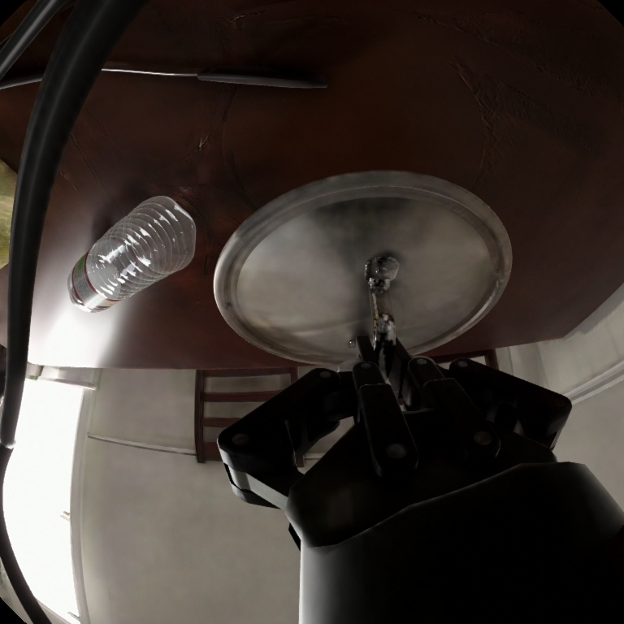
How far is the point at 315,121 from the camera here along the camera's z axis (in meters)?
0.165

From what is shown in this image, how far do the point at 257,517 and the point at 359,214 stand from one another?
1115 millimetres

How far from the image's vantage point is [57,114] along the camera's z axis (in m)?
0.013

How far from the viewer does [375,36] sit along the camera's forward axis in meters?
0.112

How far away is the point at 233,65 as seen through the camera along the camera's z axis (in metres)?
0.126

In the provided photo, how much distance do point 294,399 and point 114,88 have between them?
220 mm

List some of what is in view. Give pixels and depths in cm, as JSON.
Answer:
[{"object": "plastic water bottle", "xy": [149, 235], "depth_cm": 17.7}, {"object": "silver pot lid", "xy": [361, 250], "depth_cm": 13.8}]

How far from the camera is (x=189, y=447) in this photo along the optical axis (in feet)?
3.358

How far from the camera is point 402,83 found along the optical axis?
0.451ft

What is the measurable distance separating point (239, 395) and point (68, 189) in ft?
3.116

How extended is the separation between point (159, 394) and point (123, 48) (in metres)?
1.306

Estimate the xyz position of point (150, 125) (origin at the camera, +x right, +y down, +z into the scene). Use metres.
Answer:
(-0.113, -0.131, 0.153)

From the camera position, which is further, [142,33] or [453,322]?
[453,322]

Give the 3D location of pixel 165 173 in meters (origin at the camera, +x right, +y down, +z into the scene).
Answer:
(-0.115, -0.108, 0.190)

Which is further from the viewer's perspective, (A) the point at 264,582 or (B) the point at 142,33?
(A) the point at 264,582

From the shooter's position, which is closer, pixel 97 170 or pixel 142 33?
pixel 142 33

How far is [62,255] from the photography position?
253mm

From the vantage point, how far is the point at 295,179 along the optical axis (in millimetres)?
206
